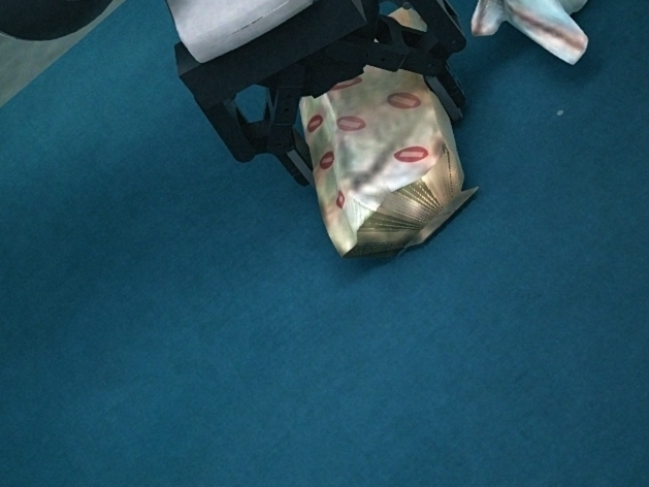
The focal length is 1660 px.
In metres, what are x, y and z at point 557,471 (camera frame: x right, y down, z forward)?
(0.106, 0.104, 0.756)

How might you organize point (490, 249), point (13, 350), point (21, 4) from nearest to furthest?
point (21, 4) → point (490, 249) → point (13, 350)

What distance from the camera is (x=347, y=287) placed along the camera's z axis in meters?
0.90

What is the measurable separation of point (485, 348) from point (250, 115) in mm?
276

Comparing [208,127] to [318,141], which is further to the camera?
[208,127]

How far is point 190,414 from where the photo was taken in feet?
2.94

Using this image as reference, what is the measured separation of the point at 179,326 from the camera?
0.94 meters

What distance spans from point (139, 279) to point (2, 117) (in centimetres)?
24.2

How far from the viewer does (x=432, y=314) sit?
0.85 m

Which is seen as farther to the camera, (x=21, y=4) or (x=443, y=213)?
(x=443, y=213)

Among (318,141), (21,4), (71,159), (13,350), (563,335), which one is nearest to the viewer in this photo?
(21,4)

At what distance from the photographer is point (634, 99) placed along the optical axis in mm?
875

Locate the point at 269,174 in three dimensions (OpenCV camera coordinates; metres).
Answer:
(-0.032, -0.041, 0.984)

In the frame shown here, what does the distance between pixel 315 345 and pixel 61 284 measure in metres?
0.21

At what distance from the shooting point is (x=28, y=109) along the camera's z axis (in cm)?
115.6

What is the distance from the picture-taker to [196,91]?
798mm

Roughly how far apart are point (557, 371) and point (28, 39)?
29.1cm

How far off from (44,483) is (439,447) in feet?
0.80

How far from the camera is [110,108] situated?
1.11 m

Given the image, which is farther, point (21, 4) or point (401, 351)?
point (401, 351)

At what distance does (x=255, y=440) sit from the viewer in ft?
2.82

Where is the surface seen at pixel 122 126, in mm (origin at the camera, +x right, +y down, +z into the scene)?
(-133, -77, 1088)

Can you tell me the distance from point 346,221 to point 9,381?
24.2 cm
